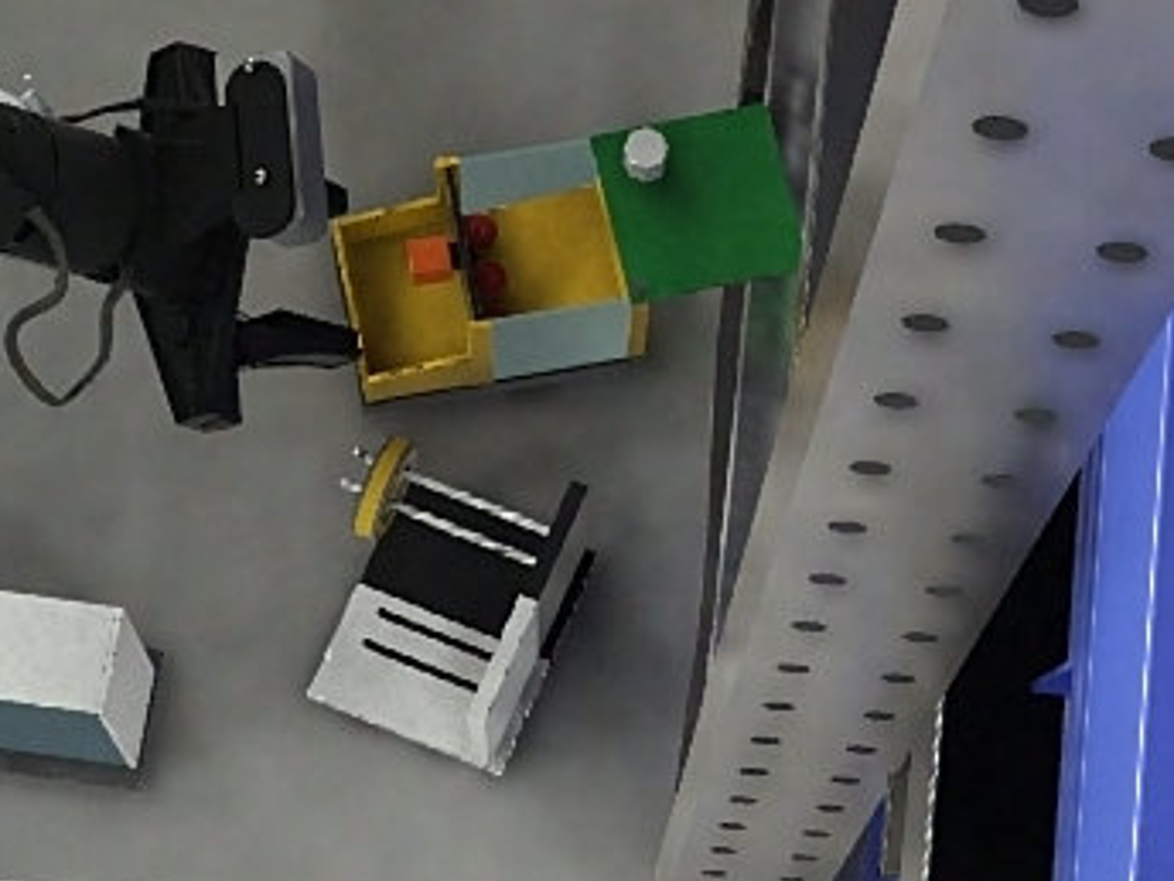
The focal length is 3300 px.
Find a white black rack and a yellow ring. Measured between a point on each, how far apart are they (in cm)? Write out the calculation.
White black rack: at (489, 578), depth ≈ 151.8 cm
Yellow ring: at (377, 520), depth ≈ 144.0 cm
Gap in the image plane ≈ 4.4 cm
Depth gap = 151.8 − 144.0 = 7.8 cm
Total distance = √(gap in the image plane² + depth gap²) = √(4.4² + 7.8²) = 9.0 cm
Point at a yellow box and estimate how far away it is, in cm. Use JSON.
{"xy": [595, 196], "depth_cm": 153.9}
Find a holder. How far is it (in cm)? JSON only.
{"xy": [63, 677], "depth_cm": 136.2}
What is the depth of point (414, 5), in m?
1.594
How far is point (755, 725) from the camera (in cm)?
100.4
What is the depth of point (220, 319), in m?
1.314
